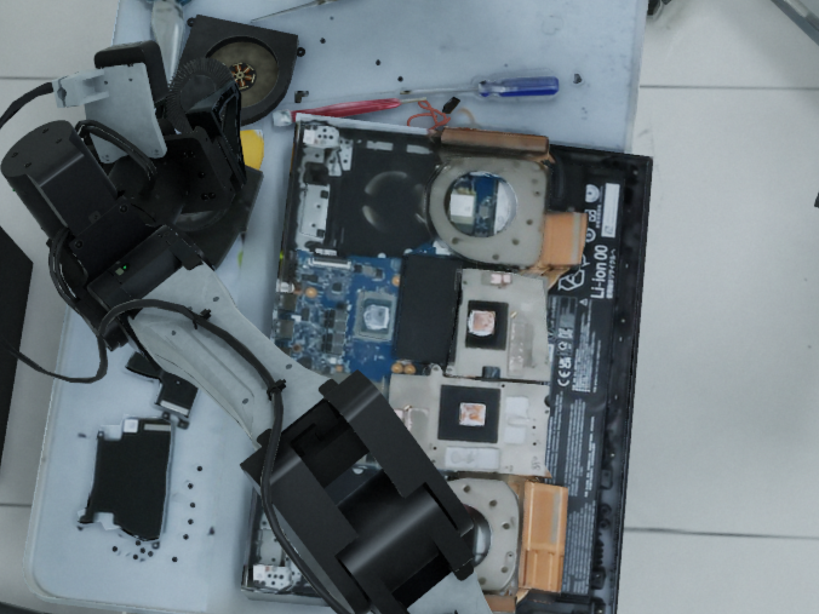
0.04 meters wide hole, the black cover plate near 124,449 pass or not Nope
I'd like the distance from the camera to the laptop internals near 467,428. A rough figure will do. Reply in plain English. The laptop internals near 467,428 appears at a camera distance of 1.8 meters.
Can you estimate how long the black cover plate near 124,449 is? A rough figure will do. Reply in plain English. The longest side of the black cover plate near 124,449 is approximately 0.1 meters.
